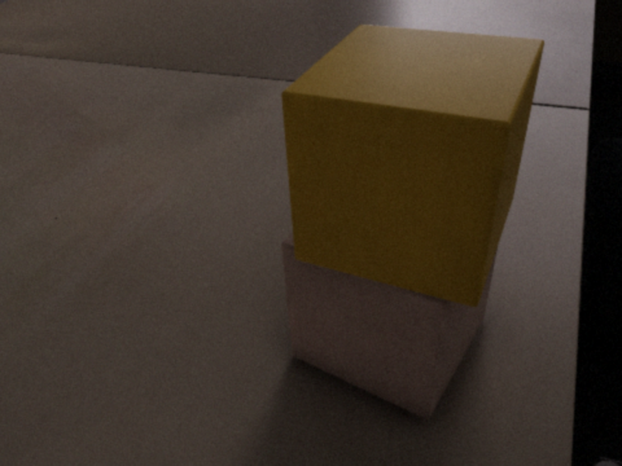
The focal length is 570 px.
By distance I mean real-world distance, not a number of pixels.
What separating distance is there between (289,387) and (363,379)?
2.9 cm

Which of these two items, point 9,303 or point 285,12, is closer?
point 9,303

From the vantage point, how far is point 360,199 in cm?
16.4

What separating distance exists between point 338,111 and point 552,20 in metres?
0.485

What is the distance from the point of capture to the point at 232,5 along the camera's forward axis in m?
0.649

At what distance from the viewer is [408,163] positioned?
0.151m

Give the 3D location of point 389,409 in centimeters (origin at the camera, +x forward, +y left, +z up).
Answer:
(21.4, -2.9, -6.6)

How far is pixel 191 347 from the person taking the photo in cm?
24.2

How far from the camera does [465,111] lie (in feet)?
0.457

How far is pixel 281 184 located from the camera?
34.2 cm

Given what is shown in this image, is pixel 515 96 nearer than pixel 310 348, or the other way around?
pixel 515 96

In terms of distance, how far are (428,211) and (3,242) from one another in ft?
0.828

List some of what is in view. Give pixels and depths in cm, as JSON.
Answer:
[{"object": "yellow cube", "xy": [376, 102], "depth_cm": 14.6}]

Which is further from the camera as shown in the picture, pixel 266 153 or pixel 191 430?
pixel 266 153

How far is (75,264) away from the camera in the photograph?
29.0 cm

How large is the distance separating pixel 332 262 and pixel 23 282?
180 mm

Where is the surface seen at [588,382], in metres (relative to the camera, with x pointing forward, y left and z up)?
(1.121, -0.535, -0.288)

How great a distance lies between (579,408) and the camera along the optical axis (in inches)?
42.35
